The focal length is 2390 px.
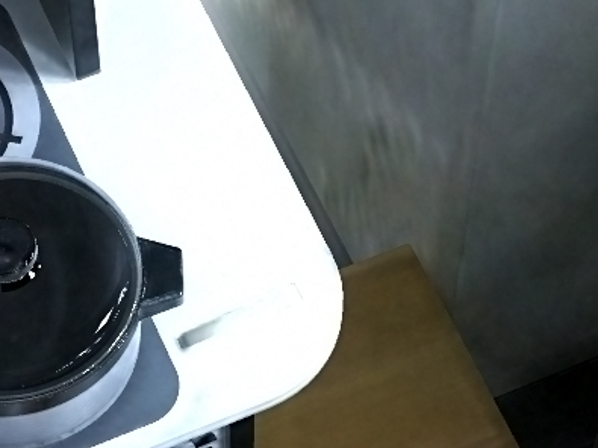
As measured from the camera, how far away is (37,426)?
1064 millimetres

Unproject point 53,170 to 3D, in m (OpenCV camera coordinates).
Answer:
(-0.113, -0.025, 1.093)

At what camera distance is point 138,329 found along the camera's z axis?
1083 mm

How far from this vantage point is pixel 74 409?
1066 millimetres

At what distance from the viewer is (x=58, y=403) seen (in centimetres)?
104.9

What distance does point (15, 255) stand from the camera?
1.029 meters

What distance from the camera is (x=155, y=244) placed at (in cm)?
107.6

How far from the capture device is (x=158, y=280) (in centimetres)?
106.8

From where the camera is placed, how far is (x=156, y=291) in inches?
41.95

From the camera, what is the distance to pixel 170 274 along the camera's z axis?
106.9 cm
